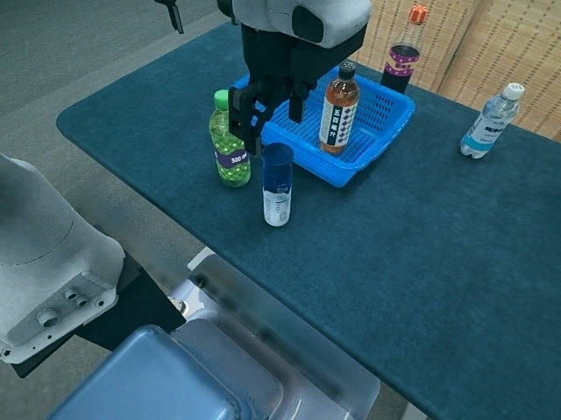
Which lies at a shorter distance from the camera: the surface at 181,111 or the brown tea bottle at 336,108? brown tea bottle at 336,108
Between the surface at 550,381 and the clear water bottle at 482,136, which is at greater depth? clear water bottle at 482,136
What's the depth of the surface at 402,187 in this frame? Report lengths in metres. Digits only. 0.652
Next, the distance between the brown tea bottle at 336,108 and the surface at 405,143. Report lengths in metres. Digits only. 0.235
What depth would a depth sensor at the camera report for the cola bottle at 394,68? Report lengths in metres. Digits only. 0.672
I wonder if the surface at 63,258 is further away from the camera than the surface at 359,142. No
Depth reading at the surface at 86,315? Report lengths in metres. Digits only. 0.480
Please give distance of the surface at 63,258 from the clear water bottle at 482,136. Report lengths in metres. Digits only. 0.791
